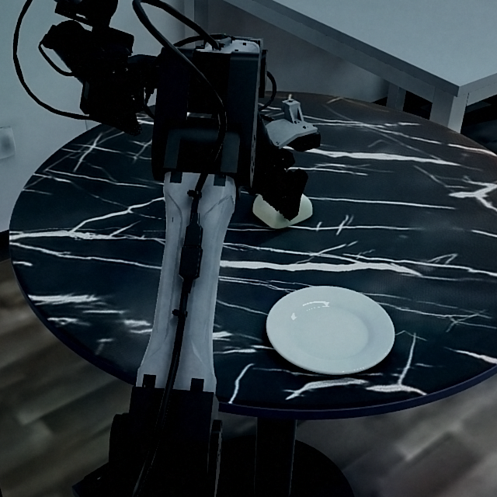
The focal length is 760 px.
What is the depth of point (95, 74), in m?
1.060
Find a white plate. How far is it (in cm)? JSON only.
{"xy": [293, 324], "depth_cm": 92.9}
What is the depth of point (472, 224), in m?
1.139
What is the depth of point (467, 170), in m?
1.270
